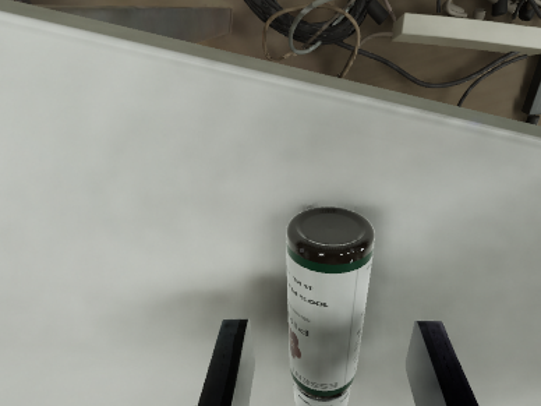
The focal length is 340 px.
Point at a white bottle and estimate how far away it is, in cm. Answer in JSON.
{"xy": [331, 271], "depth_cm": 8.4}
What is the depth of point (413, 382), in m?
0.098
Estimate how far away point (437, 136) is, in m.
0.090
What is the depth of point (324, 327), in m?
0.095
